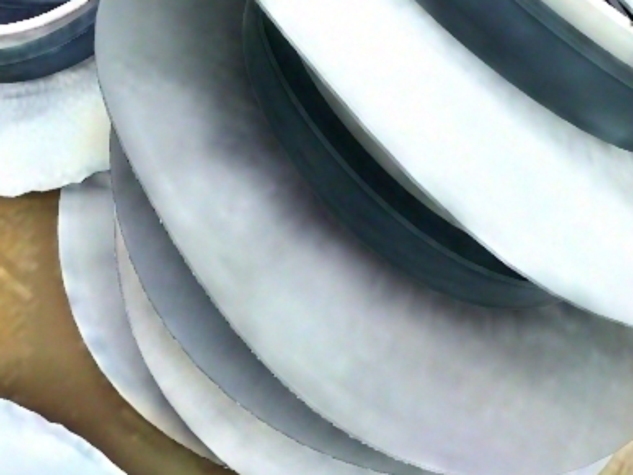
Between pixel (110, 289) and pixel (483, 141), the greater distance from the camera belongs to pixel (110, 289).
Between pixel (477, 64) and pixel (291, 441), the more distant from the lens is pixel (291, 441).
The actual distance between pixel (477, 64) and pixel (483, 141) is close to 0.011 meters.
